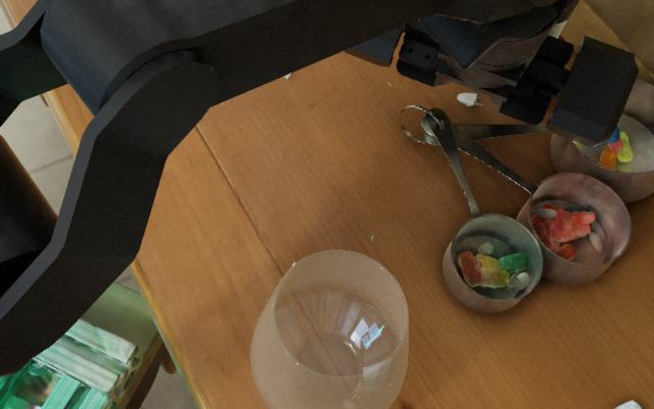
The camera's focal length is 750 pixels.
Operator: depth from camera for the small steel measuring cup at (488, 227)
A) 32.7 cm
B) 51.5 cm
Robot: B
Operator: depth from camera for the surface at (6, 181)
A) 68.3 cm
B) 24.1 cm
C) 40.5 cm
Robot: B
Operator: depth from camera for the metal measuring cup at (611, 232)
A) 33.8 cm
B) 21.6 cm
C) 52.8 cm
Robot: C
Operator: depth from camera for the green jelly sweet at (507, 263)
A) 50.3 cm
B) 80.0 cm
Robot: A
